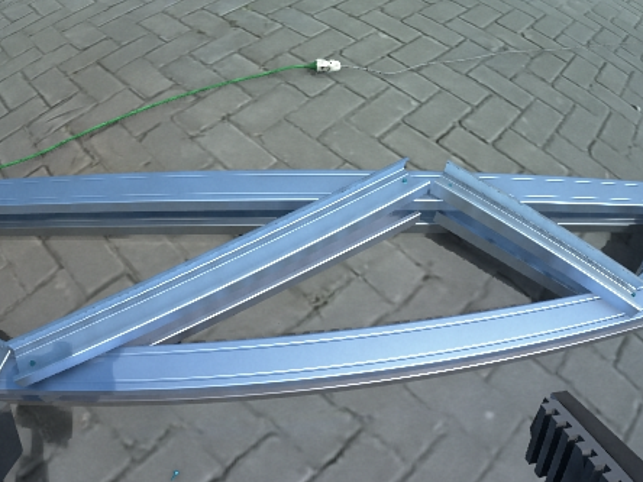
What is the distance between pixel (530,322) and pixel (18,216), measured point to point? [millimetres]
about 1068 millimetres

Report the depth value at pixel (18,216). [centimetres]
about 88.8 centimetres

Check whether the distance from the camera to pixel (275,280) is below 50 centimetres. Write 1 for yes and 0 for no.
0

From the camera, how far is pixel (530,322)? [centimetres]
about 74.9 centimetres

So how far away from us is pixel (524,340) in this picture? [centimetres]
about 73.0 centimetres

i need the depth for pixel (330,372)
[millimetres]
about 686 millimetres

